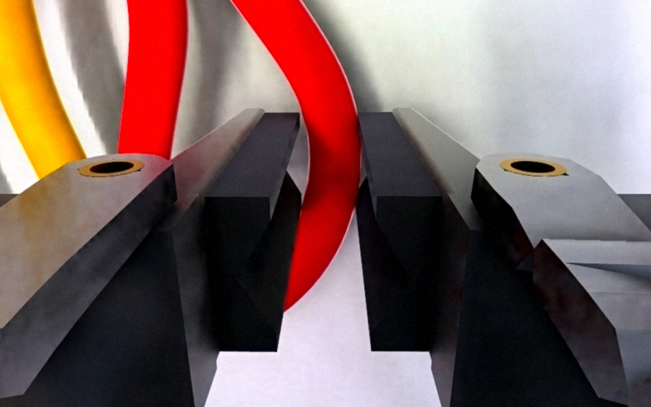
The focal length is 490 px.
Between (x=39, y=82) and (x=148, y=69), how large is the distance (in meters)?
0.024

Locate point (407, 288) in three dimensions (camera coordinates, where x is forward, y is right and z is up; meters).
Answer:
(0.061, 0.010, -0.010)

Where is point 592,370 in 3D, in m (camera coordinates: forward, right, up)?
(0.025, 0.014, -0.008)

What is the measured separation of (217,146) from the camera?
75mm

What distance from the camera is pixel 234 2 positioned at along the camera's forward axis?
96 millimetres

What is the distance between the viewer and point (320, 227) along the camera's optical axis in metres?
0.109

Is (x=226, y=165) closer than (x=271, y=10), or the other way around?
(x=226, y=165)

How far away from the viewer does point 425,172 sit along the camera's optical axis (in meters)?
0.065

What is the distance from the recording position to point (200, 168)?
6.4cm

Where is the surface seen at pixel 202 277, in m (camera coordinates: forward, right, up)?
(0.056, -0.014, -0.008)

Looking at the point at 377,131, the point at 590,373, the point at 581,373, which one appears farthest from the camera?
the point at 377,131

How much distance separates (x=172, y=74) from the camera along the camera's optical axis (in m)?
0.100

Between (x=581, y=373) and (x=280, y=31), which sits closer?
(x=581, y=373)

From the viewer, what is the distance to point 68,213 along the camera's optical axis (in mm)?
37

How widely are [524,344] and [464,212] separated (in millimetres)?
14

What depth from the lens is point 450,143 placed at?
0.249 ft

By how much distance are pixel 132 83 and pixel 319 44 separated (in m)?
0.039

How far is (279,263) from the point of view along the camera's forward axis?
77 mm

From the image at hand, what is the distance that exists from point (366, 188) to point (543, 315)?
0.203 feet

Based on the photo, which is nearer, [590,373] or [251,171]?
[590,373]

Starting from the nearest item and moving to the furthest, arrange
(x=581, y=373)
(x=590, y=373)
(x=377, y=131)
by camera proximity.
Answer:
1. (x=590, y=373)
2. (x=581, y=373)
3. (x=377, y=131)

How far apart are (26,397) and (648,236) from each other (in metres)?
0.059

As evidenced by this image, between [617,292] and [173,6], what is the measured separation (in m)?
0.093
